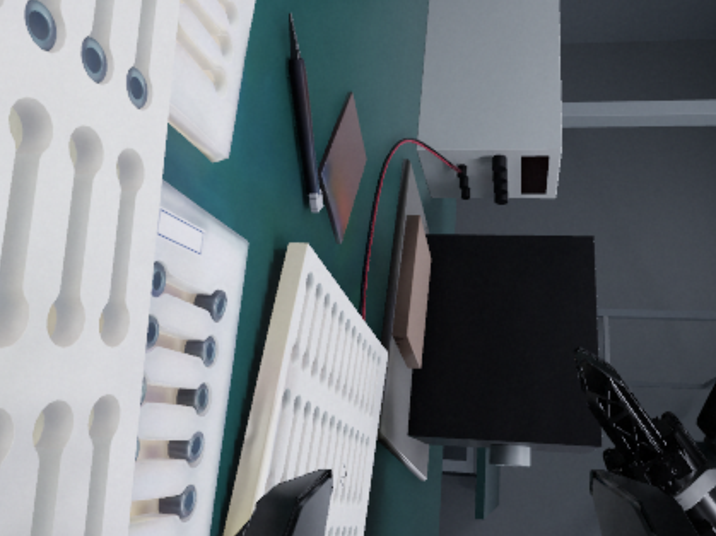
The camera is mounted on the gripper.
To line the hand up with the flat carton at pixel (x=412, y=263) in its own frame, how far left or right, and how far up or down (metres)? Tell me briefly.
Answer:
Move 0.027 m to the left and 0.063 m down.
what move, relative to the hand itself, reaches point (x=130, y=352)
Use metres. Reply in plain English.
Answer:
0.079 m to the left, 0.027 m up and 0.011 m forward in the gripper frame.
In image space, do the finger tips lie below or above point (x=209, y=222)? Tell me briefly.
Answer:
In the picture, the finger tips are below point (x=209, y=222).
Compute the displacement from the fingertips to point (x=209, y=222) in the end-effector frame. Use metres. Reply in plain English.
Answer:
0.082 m to the left, 0.046 m up and 0.076 m forward, relative to the hand.
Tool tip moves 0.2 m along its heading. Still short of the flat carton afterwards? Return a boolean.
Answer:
True
